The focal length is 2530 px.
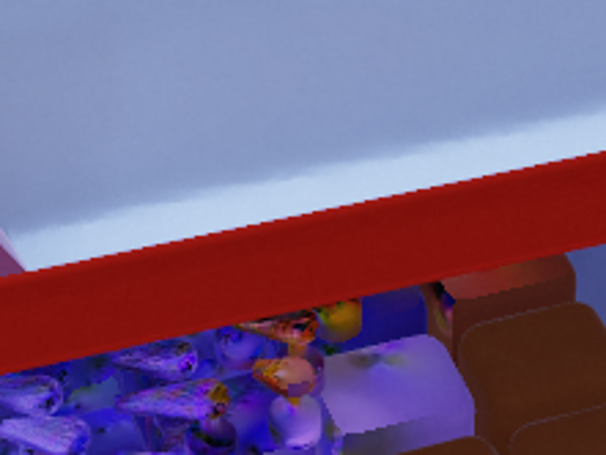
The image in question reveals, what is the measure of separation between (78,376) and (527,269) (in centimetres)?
24.3

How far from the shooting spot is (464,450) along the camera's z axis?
1.227 m

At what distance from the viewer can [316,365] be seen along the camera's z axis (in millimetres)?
1252

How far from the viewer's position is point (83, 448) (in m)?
1.183

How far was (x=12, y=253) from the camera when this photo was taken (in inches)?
40.16

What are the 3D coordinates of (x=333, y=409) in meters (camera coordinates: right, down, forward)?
(0.015, 0.090, 1.255)

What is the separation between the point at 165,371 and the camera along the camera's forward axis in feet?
3.993

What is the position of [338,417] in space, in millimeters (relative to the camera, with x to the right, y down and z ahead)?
(18, 94, 1250)

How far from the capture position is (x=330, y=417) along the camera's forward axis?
4.113 ft

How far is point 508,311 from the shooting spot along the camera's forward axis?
1.325m

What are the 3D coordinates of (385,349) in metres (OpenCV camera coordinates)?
(0.042, 0.062, 1.284)

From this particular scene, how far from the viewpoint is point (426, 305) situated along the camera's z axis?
4.432ft

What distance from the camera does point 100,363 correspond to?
1.283 meters
